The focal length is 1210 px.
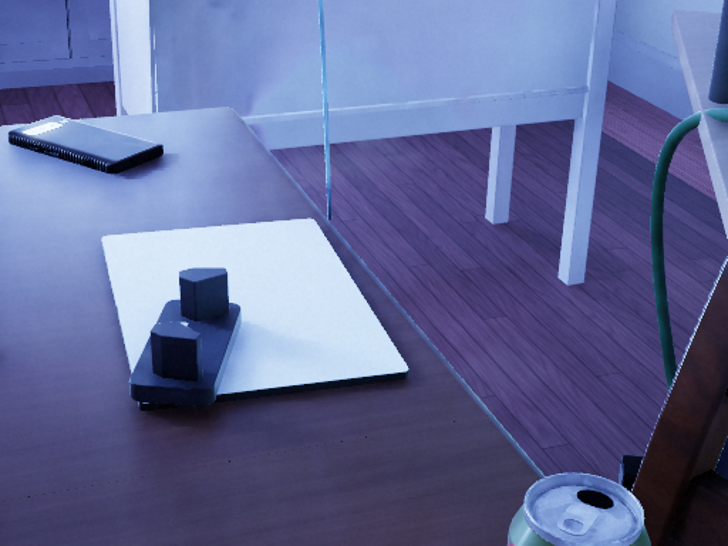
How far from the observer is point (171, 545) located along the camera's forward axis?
2.355 ft

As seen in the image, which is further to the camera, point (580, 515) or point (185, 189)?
point (185, 189)

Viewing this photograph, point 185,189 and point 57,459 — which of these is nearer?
point 57,459

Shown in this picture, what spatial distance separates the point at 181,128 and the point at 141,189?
0.196 meters

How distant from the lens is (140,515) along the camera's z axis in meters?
0.743

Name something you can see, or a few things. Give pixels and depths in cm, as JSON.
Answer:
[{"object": "black rectangular block", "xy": [195, 341], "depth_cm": 83.2}]

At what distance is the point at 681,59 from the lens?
169.7 cm

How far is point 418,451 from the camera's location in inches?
32.09

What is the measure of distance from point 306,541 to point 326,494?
0.161 feet

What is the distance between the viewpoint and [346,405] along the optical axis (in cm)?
86.5

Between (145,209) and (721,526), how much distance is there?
26.69 inches

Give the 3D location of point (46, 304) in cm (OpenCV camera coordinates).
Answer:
(-26.1, 2.6, 99.4)

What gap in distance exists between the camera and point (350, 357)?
2.996ft

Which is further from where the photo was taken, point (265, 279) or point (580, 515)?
point (265, 279)

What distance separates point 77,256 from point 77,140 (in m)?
0.276

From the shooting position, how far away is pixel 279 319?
3.171 ft

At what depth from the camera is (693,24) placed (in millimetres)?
1804

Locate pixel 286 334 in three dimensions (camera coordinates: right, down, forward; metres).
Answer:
(-0.060, 0.048, 0.943)
